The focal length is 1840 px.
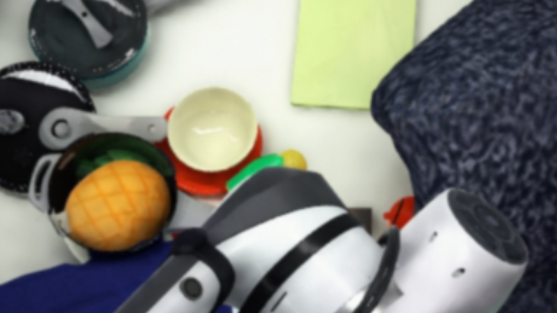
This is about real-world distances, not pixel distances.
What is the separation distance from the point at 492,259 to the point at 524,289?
1.231ft

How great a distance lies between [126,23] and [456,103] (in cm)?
36.5

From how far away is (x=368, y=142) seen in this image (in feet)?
5.57

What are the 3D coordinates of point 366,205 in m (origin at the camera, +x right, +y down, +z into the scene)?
(0.081, 0.045, 1.677)

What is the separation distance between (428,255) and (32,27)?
2.124 ft

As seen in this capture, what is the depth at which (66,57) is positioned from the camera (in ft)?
5.62

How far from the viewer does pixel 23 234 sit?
1.68 m

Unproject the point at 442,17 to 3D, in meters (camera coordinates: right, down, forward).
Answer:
(0.155, -0.132, 1.740)

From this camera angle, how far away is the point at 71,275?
159.4 cm

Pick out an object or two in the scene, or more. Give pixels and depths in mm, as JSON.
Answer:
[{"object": "light yellow sheet", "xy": [363, 12], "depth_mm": 1738}, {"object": "pale yellow bowl", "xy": [202, 114], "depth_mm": 1705}, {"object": "black pot", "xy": [183, 208], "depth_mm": 1601}]

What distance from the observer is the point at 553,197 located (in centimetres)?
152.0

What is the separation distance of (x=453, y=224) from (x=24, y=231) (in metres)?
0.59

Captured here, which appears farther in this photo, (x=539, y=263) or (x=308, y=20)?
(x=308, y=20)

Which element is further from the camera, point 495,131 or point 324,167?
point 324,167

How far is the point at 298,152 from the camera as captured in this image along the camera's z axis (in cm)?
165.9

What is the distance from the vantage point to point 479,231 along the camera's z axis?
1.21 metres

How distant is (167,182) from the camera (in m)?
1.68

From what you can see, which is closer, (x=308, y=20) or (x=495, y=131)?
(x=495, y=131)
